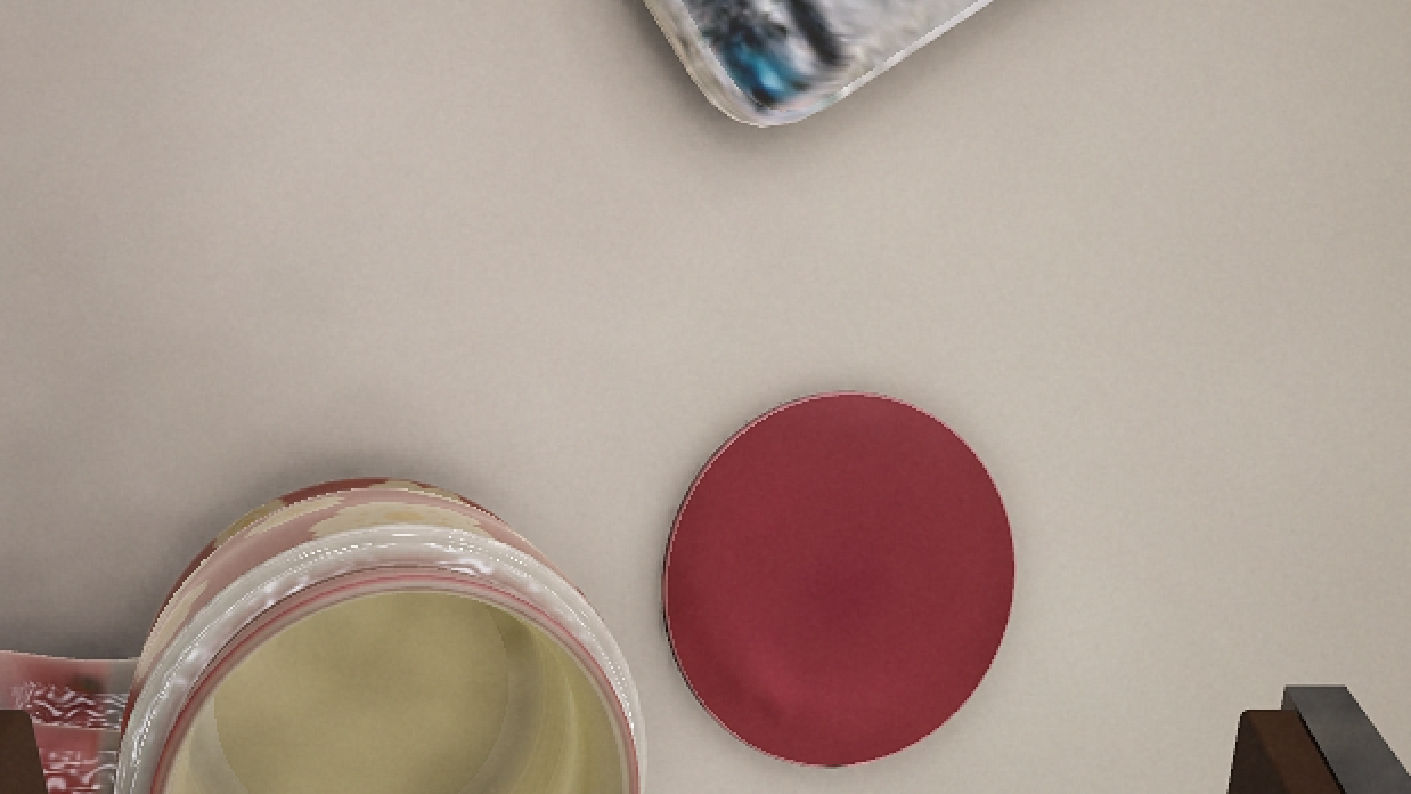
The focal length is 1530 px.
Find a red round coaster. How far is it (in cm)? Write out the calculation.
Pixel: (851, 624)
Edges: (754, 748), (922, 411)
Apparent span = √((922 - 754)² + (748 - 411)²) = 377 px
True span ≈ 9.0 cm
Depth = focal length × true span / apparent span = 1530 × 9.0 / 377 = 36.5 cm
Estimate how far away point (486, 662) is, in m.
0.34
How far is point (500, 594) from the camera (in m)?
0.25
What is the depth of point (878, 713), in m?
0.37
